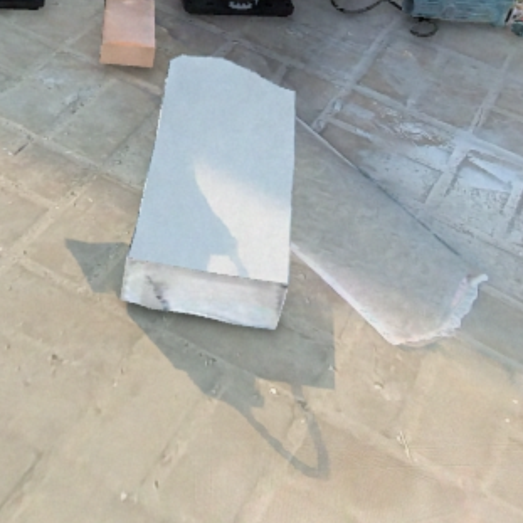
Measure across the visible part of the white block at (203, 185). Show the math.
Actual span ≈ 19.4 cm
Opposite edges: (146, 175), (292, 202)
Span in pixels = √((292 - 146)² + (202 - 175)²) = 148 px
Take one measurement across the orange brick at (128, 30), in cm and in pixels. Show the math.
Actual span ≈ 8.3 cm
Opposite edges: (102, 28), (154, 32)
Span in pixels = √((154 - 102)² + (32 - 28)²) = 52 px
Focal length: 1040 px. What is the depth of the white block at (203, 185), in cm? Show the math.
Depth = focal length × actual span / span in pixels = 1040 × 19.4 / 148 = 136.3 cm
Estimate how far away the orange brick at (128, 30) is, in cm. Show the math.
Depth = focal length × actual span / span in pixels = 1040 × 8.3 / 52 = 166.0 cm
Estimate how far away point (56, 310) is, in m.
1.28
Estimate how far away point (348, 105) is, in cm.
169.0
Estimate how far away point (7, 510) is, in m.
1.07
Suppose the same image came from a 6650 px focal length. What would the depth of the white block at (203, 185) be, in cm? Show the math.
Depth = focal length × actual span / span in pixels = 6650 × 19.4 / 148 = 871.7 cm
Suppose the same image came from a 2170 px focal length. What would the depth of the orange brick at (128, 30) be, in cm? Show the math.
Depth = focal length × actual span / span in pixels = 2170 × 8.3 / 52 = 346.4 cm
